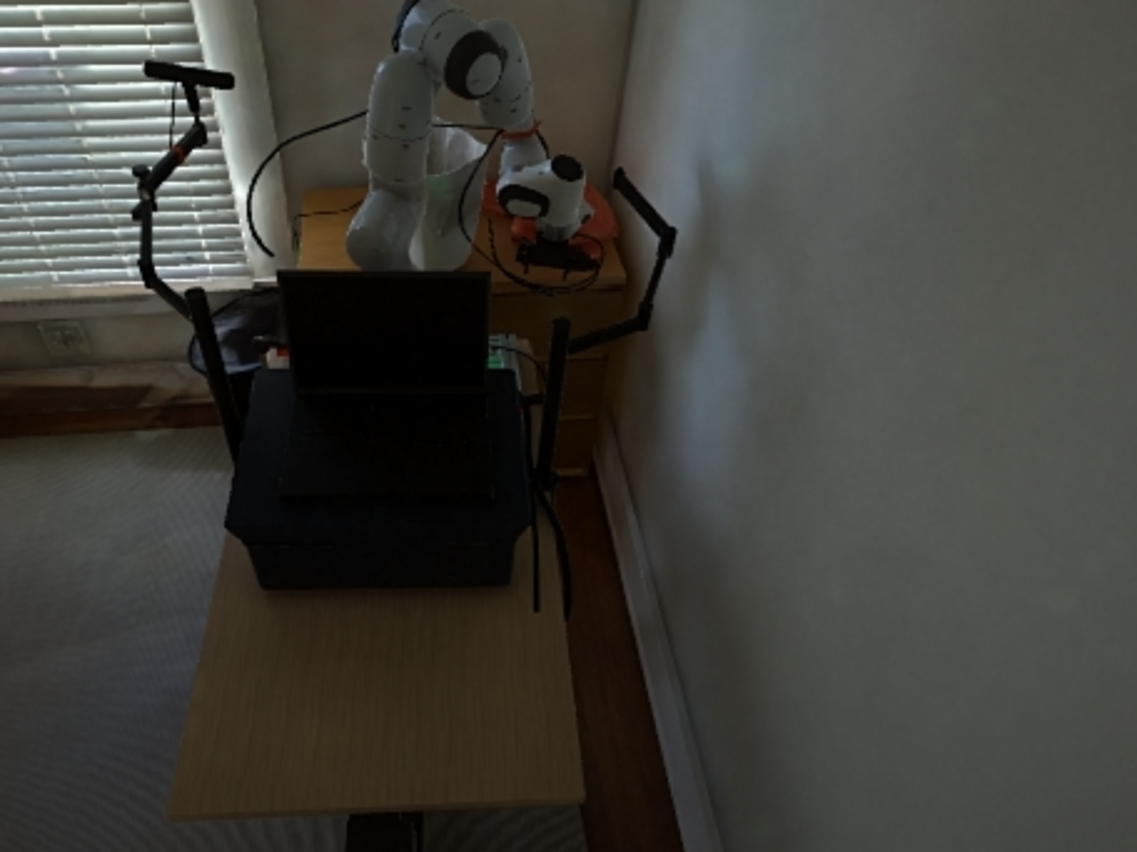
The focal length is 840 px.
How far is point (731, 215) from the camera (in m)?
1.553
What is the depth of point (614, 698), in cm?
216.1
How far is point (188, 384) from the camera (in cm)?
277.7
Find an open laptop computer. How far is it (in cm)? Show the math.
Location: (425, 437)
Endpoints: (385, 269), (385, 500)
Span in pixels = 500 - 269 = 231 px
Actual span ~ 37.8 cm
Depth = focal length * actual span / span in pixels = 840 * 37.8 / 231 = 137.5 cm
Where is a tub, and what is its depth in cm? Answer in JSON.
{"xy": [310, 559], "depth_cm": 140.3}
